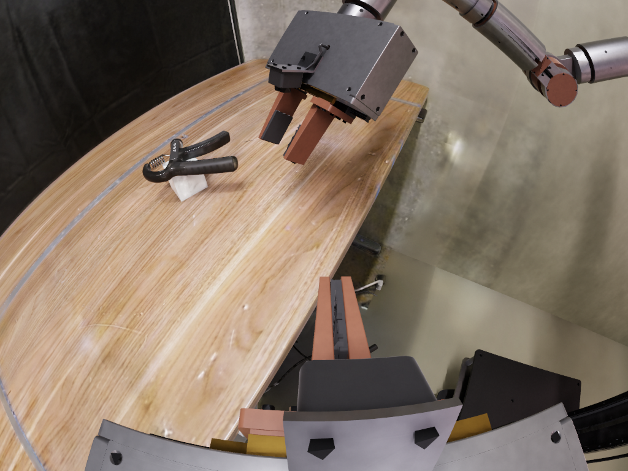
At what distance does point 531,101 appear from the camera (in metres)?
0.63

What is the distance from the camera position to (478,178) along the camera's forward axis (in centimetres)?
93.0

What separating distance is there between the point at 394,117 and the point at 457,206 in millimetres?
639

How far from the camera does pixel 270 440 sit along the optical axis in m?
0.06

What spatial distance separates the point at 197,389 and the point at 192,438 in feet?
0.17

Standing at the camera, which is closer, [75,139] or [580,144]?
[75,139]

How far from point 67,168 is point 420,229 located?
54.49 inches

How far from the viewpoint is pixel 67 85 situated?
417 millimetres

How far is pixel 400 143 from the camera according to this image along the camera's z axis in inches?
20.83

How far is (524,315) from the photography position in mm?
1147

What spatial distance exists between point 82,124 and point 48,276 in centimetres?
44.9

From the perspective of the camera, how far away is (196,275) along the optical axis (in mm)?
327

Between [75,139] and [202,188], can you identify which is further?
[75,139]

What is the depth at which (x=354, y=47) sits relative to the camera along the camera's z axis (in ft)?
0.65

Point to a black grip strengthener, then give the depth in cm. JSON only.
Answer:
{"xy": [179, 166], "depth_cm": 36.5}

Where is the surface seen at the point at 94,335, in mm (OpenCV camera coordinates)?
(-282, 128, 262)

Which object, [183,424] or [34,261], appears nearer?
[183,424]

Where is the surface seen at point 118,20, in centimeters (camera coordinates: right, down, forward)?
(-53.2, -58.5, 45.6)
